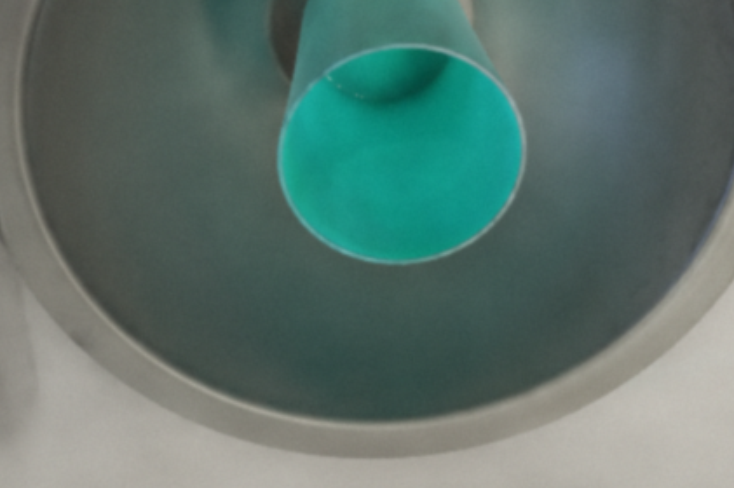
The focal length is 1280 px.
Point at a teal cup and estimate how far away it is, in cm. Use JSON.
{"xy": [417, 112], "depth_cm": 30.7}
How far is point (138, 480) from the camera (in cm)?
30.6
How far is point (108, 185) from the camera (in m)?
0.288
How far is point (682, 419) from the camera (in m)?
0.299
